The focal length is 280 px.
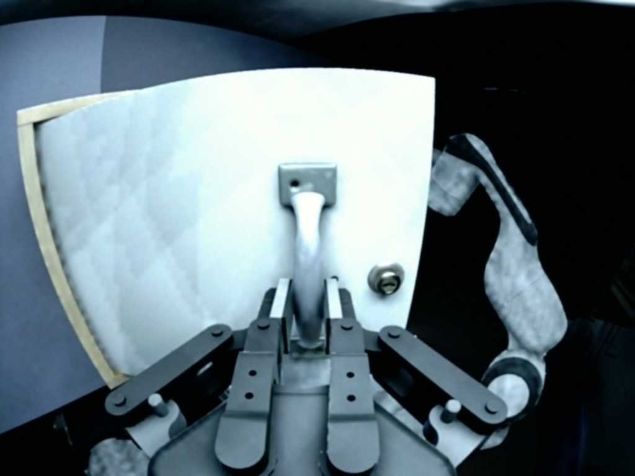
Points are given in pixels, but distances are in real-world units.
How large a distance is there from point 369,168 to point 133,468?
63.9cm

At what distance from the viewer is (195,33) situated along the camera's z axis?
34.5 cm

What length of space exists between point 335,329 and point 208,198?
9.6cm

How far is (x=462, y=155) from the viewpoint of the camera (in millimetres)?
430

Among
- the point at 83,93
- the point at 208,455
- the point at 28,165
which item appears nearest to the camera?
the point at 208,455

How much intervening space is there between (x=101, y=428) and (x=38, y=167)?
1.849 ft

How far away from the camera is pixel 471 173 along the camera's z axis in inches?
17.09

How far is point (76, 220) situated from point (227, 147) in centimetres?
13.0

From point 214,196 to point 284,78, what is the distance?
0.237ft

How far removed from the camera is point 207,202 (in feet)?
0.469

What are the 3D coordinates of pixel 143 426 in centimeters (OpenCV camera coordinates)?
(-5.6, 6.0, 6.1)

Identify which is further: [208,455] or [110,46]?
[110,46]

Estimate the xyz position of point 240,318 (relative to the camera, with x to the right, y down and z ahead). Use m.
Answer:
(-0.051, 0.054, 0.174)

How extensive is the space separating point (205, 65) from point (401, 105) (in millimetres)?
419

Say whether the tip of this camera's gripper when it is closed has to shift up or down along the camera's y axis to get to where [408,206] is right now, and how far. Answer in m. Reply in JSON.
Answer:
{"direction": "up", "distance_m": 0.051}

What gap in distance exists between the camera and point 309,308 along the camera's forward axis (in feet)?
0.451

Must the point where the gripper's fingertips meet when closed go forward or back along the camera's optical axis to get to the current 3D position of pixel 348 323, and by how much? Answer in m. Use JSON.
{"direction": "back", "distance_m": 0.039}

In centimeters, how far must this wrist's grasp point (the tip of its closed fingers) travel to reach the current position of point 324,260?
2.6

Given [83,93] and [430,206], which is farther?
[430,206]

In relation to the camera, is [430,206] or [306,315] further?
[430,206]

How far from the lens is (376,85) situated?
0.121 meters

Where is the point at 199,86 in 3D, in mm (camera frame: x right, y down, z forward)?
(-60, -78, 118)

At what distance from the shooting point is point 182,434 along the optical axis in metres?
0.058

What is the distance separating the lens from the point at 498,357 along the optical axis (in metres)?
0.354

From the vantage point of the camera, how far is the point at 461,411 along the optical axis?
66 mm

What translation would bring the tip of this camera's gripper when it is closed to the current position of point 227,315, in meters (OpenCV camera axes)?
(-0.055, 0.019, 0.028)

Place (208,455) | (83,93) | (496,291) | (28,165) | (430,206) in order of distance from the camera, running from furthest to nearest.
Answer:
(430,206), (496,291), (83,93), (28,165), (208,455)
